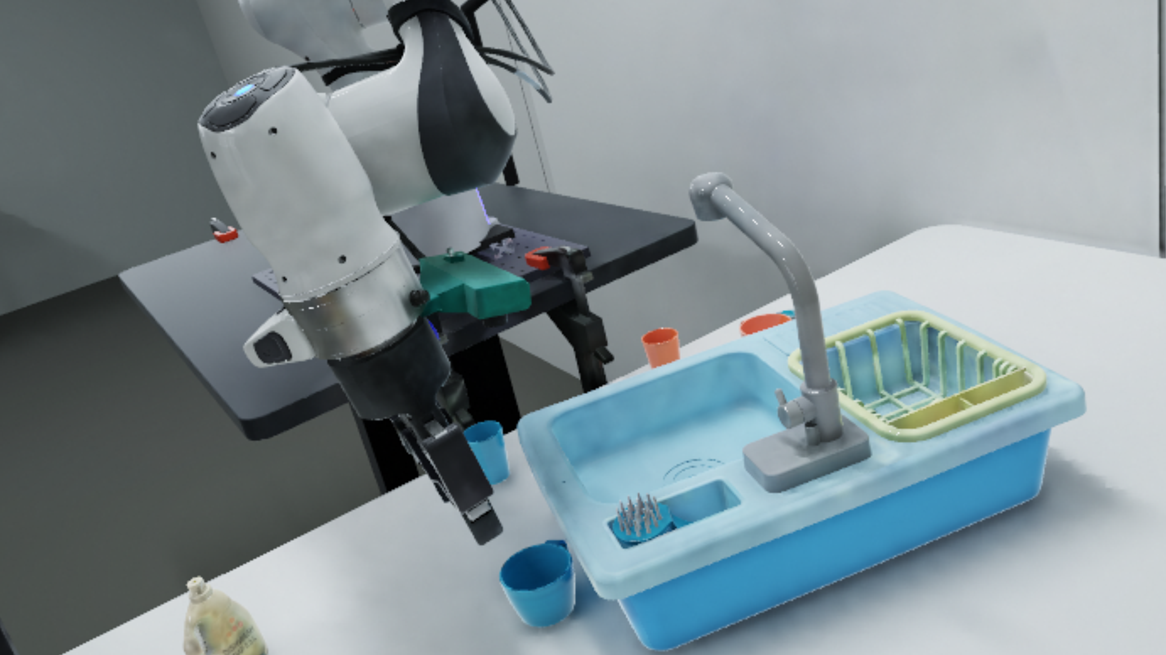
Of the light blue toy sink near (701, 438) and the yellow dish rack near (939, 417), the shallower in depth is the yellow dish rack.
The physical width of the blue mug near (527, 579) comes out to 5.5 centimeters.
Measured from the camera, the beige bottle near (242, 650) is 74.8 centimeters away.
The depth of the blue mug near (527, 579) is 76.7 centimeters.
